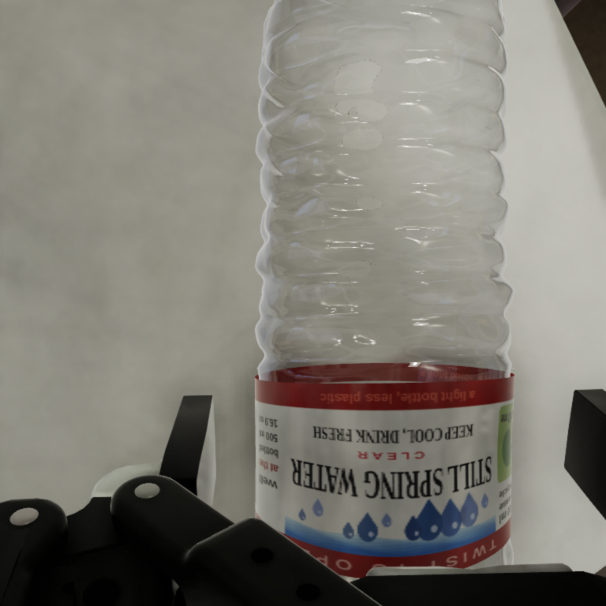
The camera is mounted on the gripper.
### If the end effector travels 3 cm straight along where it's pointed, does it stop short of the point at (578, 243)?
yes

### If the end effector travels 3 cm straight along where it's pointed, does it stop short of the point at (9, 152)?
yes

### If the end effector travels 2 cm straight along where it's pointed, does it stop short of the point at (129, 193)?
yes

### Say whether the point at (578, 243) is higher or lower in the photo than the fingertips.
higher

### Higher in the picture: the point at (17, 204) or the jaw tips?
the point at (17, 204)

